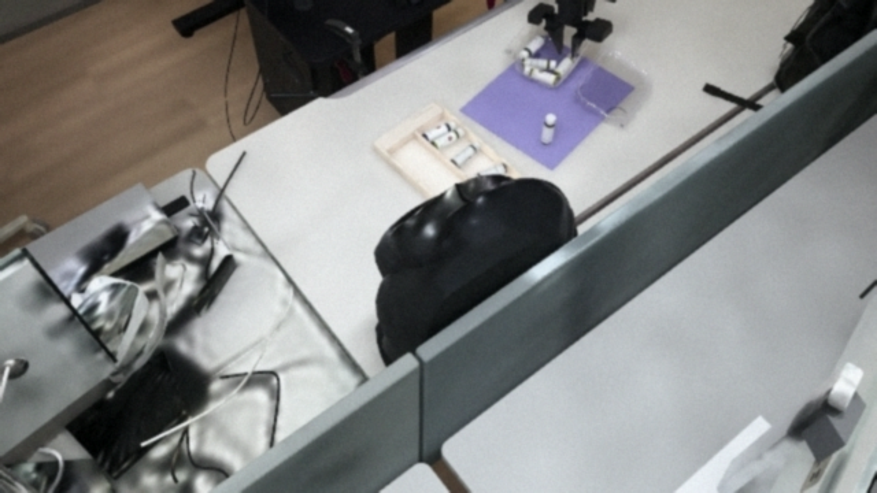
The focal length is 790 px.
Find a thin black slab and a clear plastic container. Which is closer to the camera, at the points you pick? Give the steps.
Thin black slab: pixel (219, 275), depth ~ 149.9 cm
Clear plastic container: pixel (606, 96), depth ~ 178.8 cm
Comparison: 149.9 < 178.8
Closer: thin black slab
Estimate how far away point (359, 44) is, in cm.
180.3
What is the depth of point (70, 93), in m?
2.736
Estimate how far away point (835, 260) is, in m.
1.595
